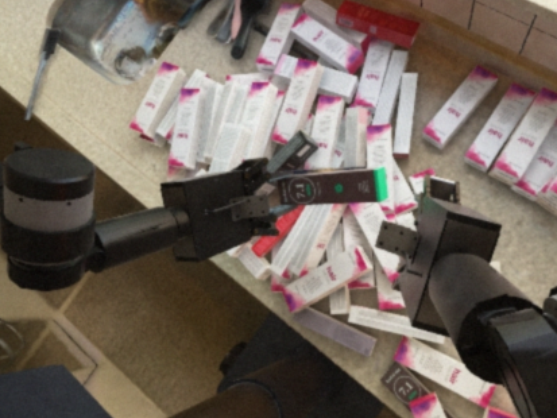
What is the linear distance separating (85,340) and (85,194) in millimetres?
1876

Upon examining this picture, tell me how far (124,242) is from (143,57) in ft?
3.326

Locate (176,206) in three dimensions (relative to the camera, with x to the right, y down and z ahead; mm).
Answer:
(-112, -2, 486)

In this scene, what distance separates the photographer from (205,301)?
1.831 metres

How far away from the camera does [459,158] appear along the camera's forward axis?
771 mm

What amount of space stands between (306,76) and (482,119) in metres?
0.343

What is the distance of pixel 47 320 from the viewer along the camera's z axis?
201.8 centimetres

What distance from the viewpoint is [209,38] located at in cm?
100.7

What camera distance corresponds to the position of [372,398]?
4.266 ft

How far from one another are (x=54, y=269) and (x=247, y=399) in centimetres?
51.4

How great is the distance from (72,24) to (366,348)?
1.172 meters

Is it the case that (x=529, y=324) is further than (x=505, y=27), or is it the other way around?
(x=505, y=27)

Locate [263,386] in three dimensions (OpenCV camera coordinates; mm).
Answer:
(-26, 355, 847)

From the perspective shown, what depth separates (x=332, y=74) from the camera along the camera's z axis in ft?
2.728

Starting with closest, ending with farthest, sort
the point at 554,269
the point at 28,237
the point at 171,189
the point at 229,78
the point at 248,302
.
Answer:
the point at 28,237, the point at 171,189, the point at 554,269, the point at 229,78, the point at 248,302

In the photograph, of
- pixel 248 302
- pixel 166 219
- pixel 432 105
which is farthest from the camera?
pixel 248 302

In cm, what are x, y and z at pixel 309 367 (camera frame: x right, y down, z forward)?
(8.7, 42.4, 112.3)

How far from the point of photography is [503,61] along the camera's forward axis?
0.740 m

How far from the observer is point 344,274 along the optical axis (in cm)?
70.6

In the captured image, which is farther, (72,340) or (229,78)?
(72,340)

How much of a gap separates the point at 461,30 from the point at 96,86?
2.764 ft

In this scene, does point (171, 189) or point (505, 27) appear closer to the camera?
point (171, 189)

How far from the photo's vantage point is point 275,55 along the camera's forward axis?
34.50 inches
